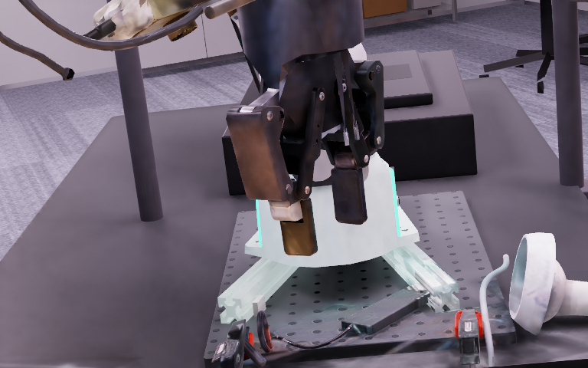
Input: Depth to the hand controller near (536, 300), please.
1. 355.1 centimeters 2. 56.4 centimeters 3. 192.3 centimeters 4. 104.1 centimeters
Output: 4
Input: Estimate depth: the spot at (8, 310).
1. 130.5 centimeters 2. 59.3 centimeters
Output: 1
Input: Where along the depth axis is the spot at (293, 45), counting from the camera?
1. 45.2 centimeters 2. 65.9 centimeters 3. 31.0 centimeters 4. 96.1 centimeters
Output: 2
